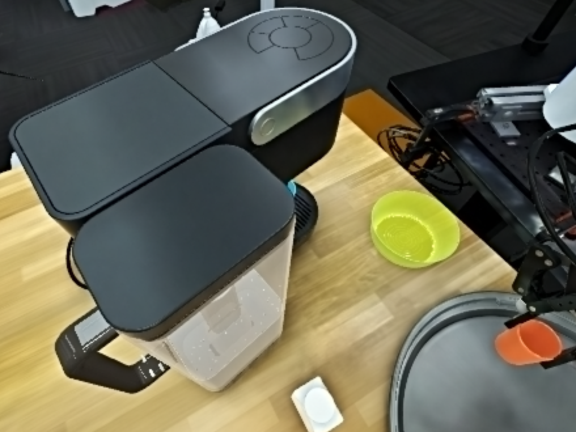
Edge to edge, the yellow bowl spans 12.5 cm.
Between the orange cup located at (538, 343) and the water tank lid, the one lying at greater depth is the orange cup.
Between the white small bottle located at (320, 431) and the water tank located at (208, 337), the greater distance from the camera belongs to the white small bottle.
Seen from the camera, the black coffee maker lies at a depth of 23.9 cm.
